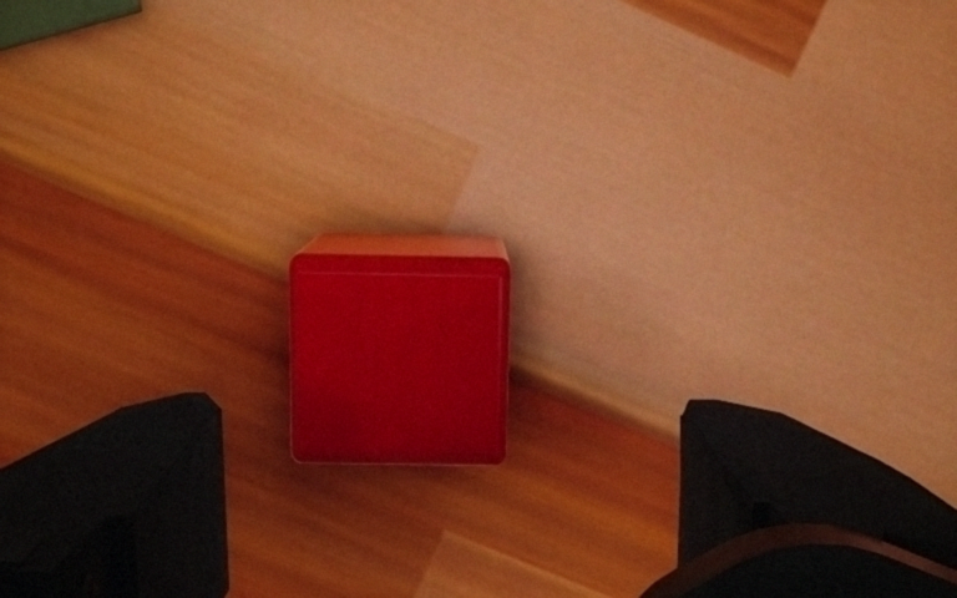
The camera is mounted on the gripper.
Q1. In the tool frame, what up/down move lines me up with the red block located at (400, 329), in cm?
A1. Up by 1.5 cm.

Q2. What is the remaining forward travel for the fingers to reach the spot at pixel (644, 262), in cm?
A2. 5.1 cm.

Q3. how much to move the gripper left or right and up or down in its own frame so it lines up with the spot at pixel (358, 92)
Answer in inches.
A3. Left by 0.6 in, up by 1.8 in.

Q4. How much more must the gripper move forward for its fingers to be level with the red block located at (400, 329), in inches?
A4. 0.8 in.

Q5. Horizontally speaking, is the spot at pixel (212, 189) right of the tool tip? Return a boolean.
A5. False

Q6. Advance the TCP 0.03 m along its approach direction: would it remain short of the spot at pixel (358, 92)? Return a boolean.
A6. True

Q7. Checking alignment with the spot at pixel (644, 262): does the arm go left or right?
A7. Right.

